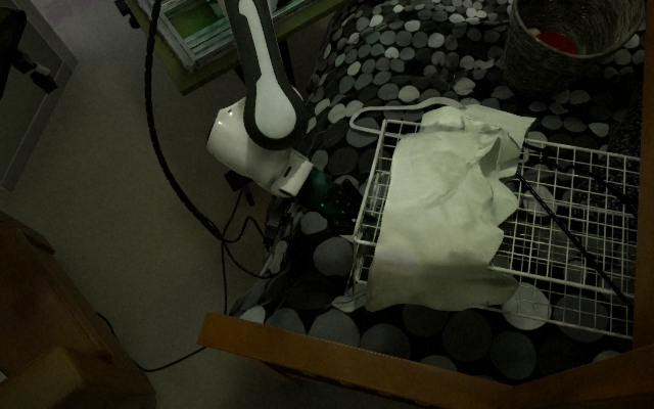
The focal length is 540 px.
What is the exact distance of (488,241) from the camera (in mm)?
831

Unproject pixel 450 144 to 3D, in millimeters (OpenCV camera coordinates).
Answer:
(202, -98, 892)

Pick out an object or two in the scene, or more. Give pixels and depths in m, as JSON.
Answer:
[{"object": "white clothes hanger", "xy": [455, 102], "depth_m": 1.360}, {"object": "white cloth", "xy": [438, 273], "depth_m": 0.877}]

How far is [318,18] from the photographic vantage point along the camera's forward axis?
4.990 ft

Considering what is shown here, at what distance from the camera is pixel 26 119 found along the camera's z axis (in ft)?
7.51

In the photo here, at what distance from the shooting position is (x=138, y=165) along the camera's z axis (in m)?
2.28

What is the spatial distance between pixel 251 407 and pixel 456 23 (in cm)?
139.3

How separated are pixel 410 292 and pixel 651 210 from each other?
484 millimetres

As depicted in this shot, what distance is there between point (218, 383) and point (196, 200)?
719 mm

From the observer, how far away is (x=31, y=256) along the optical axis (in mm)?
1700

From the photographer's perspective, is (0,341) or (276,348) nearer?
(276,348)

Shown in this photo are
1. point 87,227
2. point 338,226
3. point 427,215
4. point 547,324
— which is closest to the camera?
point 427,215

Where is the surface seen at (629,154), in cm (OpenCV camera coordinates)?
(65.5, -10.7, 117.6)

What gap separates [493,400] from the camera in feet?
3.18

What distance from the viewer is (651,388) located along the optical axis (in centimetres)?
43.0

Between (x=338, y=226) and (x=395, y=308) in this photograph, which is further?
(x=395, y=308)

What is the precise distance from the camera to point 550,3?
52.78 inches

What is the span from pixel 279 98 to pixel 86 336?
44.10 inches
